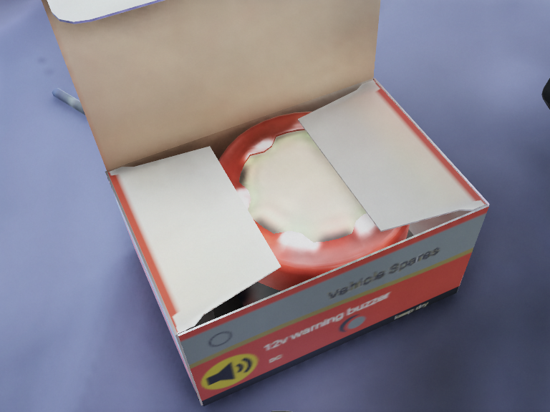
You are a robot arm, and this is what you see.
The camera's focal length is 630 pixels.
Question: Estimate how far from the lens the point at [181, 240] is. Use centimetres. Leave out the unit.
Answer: 14.9

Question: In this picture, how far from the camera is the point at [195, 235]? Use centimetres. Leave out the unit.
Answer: 14.9

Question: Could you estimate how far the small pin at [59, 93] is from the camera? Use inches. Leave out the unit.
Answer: 9.5

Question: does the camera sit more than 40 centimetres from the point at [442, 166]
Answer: No.

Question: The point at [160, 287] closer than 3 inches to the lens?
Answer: No.

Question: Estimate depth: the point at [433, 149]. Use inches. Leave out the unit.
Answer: 6.4

